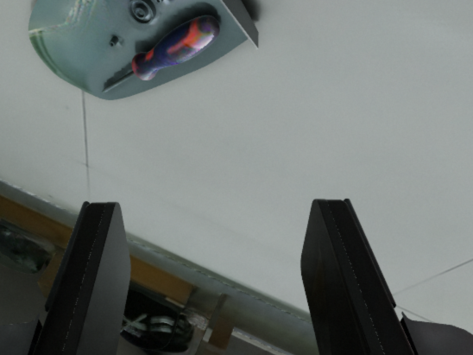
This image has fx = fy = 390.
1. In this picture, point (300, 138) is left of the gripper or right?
right
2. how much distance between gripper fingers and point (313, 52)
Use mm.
358
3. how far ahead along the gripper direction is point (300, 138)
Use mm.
365
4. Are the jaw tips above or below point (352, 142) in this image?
below
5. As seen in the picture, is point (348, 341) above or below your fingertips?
below
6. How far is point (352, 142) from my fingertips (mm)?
420
